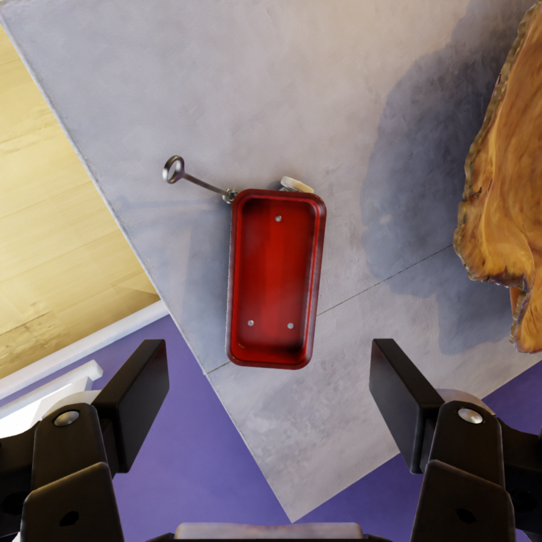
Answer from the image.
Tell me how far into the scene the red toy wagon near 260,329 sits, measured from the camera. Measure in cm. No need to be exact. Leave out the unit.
19
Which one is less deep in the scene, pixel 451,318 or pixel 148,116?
pixel 148,116
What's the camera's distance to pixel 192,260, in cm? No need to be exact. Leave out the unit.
20
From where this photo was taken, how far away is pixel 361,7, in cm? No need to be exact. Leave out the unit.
18
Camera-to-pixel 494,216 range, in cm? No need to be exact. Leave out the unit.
25
